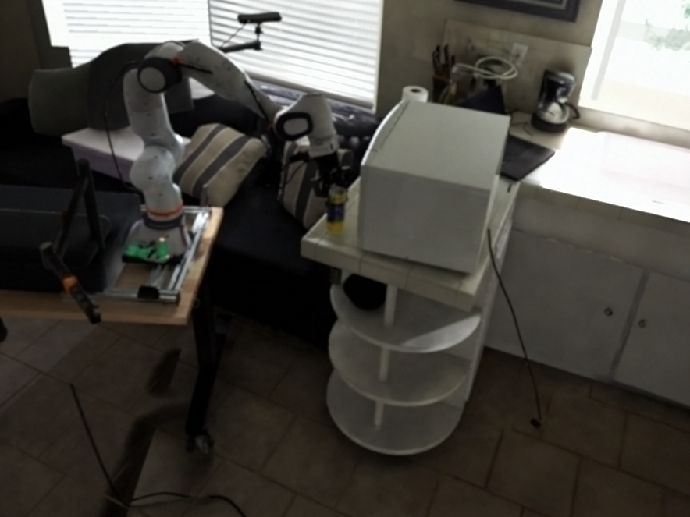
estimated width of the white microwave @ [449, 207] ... 0.39 m.
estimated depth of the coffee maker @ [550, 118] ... 2.71 m.
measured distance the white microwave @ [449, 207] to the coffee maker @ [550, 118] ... 1.16 m.
